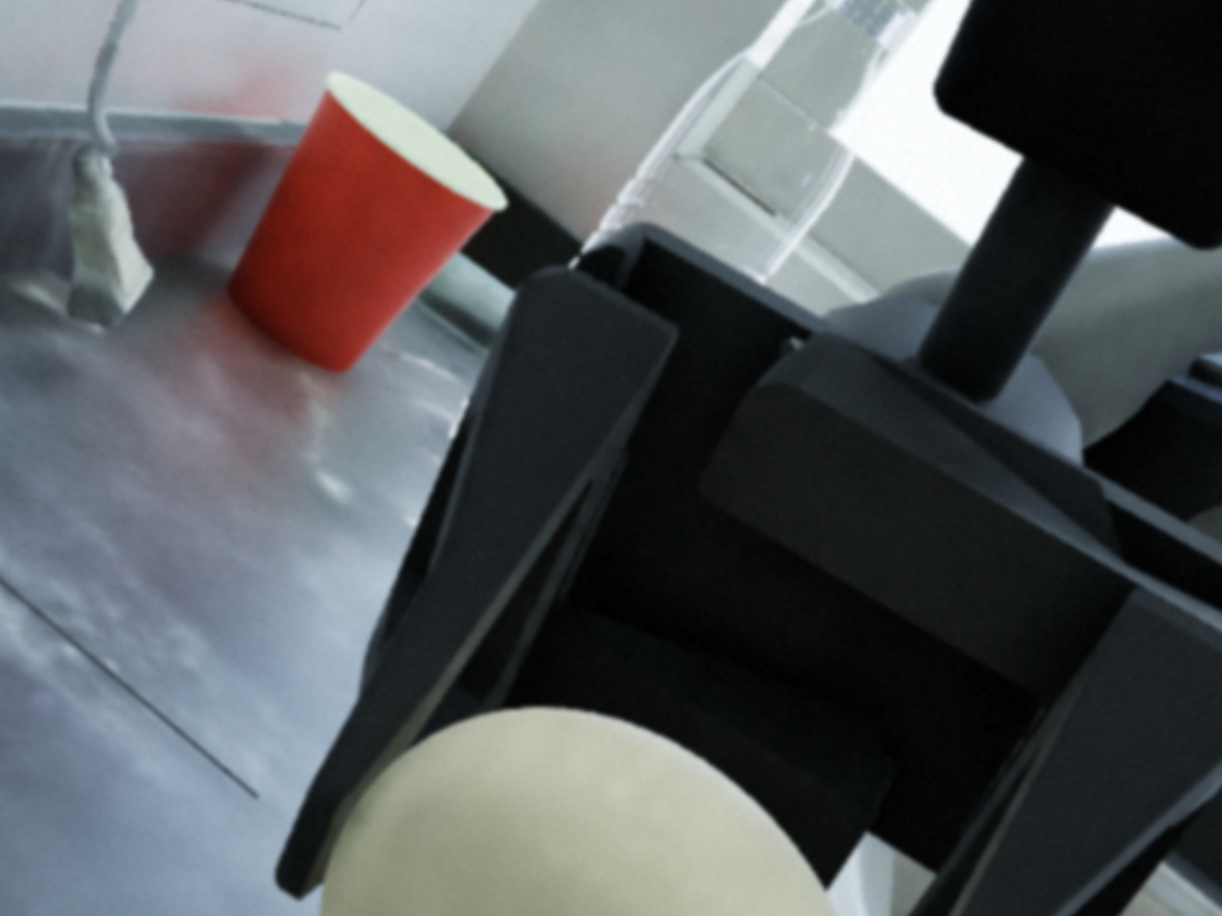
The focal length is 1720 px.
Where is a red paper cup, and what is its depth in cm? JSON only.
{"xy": [304, 292], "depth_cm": 59.4}
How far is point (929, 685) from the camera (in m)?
0.243
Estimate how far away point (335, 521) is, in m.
0.508
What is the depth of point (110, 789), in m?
0.330
